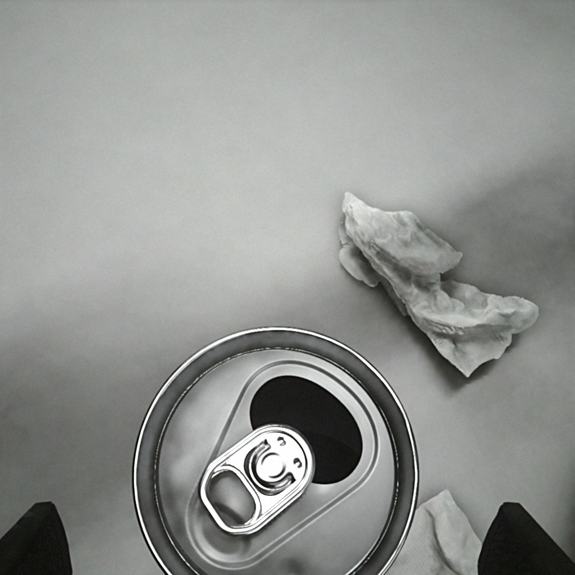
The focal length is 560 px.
Query: How does the arm need to move the fingertips, in the gripper frame, to reach the surface at 257,13 in mm? Tell me briefly.
Result: 16 mm to the left, 112 mm up and 295 mm forward from the fingertips.
Query: How far do you have to raise or lower the gripper, in its own frame, to point straight at the surface at 209,204 in mm? Tell me briefly.
Result: Offset is 18 mm up.
Query: Is it a move to the right to line the TCP up with the crumpled white tissue at 447,313?
Result: Yes
Query: How far is it, along the gripper's heading, from the fingertips to the crumpled white tissue at 447,313 in mm? Tell me briefly.
Result: 128 mm more.
Query: How far must I translate sideways so my jaws align with the surface at 541,276 in mm? Tell me briefly.
Result: Just about 129 mm to the right.
Query: How far in the gripper's pointing direction does the surface at 541,276 lie beyond the fingertips in mm? Tell me briefly.
Result: That'd be 168 mm.
